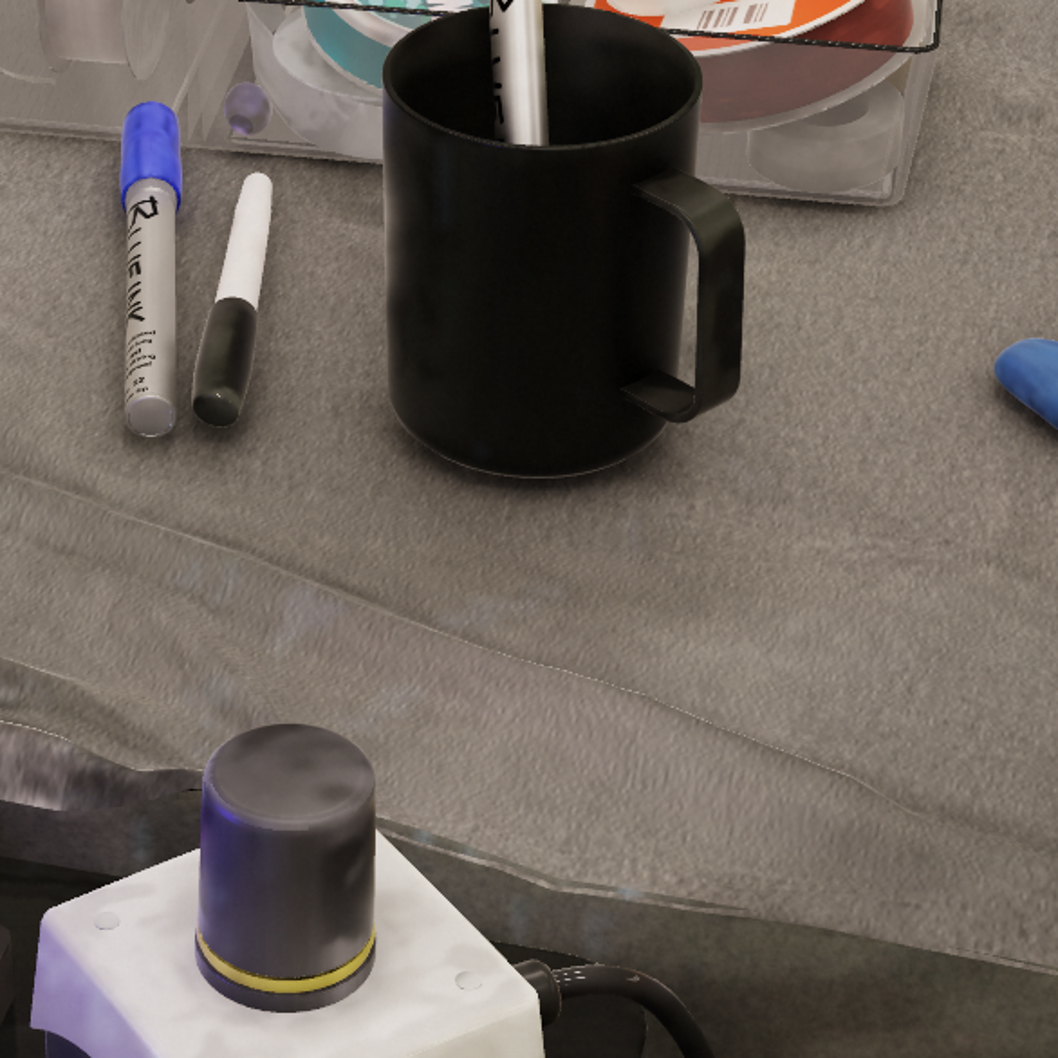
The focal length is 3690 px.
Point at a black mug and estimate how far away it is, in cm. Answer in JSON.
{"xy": [511, 235], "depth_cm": 93.1}
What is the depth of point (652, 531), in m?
0.96
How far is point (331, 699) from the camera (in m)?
0.90
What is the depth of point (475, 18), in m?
0.98
